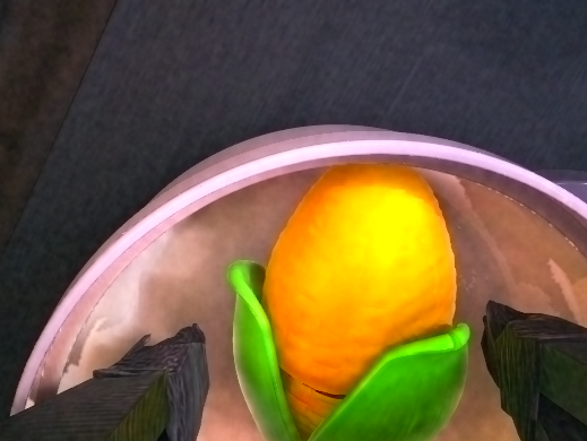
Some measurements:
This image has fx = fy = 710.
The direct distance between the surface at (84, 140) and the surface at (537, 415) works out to eleven centimetres.
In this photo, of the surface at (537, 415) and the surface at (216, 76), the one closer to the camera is the surface at (537, 415).
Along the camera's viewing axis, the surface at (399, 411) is twelve centimetres out.
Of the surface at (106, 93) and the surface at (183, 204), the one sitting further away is the surface at (106, 93).
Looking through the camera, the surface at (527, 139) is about sixteen centimetres away.
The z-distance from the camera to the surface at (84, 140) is sixteen centimetres.
